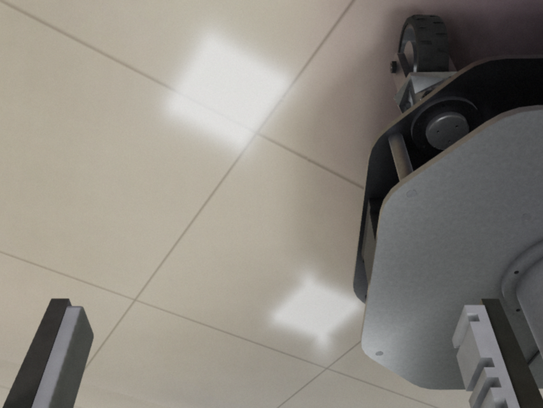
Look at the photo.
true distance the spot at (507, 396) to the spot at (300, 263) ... 1239 mm
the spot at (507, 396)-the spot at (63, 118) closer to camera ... the spot at (507, 396)
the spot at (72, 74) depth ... 996 mm
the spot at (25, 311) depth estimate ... 1452 mm
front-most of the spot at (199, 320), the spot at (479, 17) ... the spot at (479, 17)
